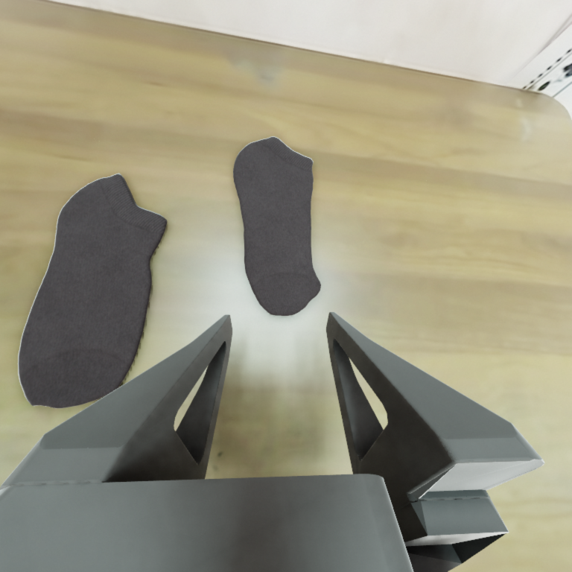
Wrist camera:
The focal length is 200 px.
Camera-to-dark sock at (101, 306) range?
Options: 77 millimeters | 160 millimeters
160 millimeters
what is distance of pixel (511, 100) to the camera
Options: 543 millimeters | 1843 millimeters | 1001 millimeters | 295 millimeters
295 millimeters
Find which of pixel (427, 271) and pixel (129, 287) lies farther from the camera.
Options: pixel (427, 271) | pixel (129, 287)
pixel (427, 271)
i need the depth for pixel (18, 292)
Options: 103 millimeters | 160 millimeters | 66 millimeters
160 millimeters
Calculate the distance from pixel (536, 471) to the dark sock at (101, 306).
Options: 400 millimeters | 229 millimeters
400 millimeters
